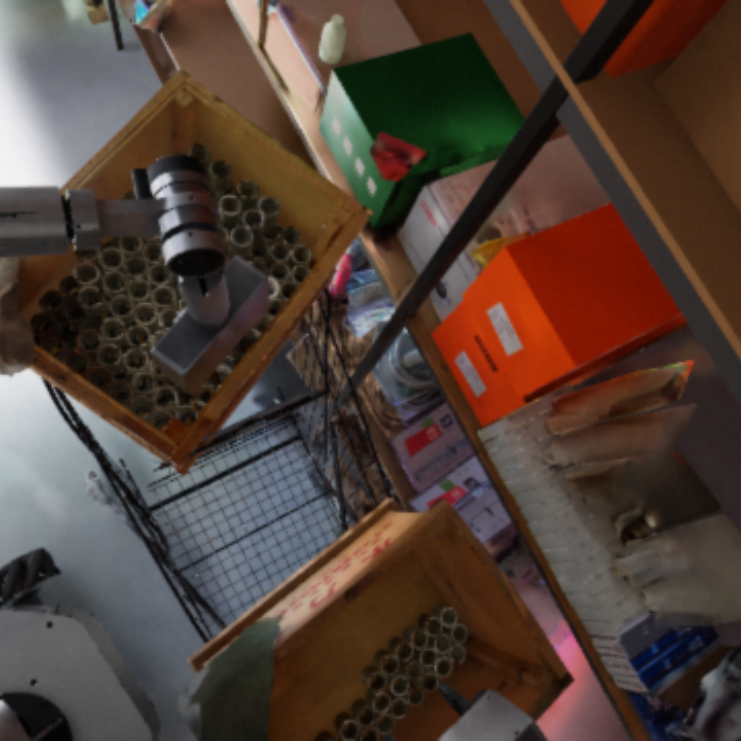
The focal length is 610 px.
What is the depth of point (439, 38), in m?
1.087
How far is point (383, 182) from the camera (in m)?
0.851
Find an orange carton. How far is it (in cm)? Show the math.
Location: (546, 289)
Endpoints: (535, 234), (599, 357)
Size in the image = √((599 − 535)² + (357 − 234)²) = 139 px
True size ≈ 15.1 cm
Distance = focal length × true size ÷ size in the image = 610 × 15.1 ÷ 139 = 66.3 cm
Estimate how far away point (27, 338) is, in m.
0.682
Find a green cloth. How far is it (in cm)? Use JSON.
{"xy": [215, 694], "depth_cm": 70.8}
